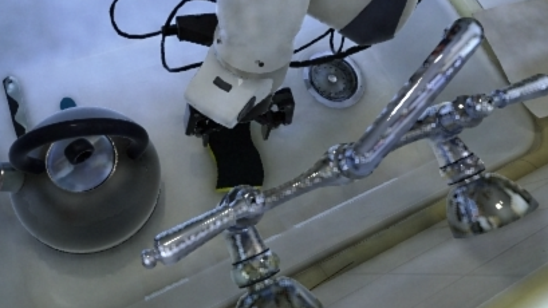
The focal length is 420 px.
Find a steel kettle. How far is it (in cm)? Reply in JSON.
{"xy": [82, 212], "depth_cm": 46.9}
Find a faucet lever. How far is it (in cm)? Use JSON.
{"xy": [245, 202], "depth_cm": 25.7}
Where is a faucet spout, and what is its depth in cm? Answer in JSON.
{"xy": [385, 130], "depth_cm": 31.4}
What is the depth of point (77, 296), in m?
0.54
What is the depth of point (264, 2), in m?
0.35
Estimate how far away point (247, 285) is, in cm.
29.3
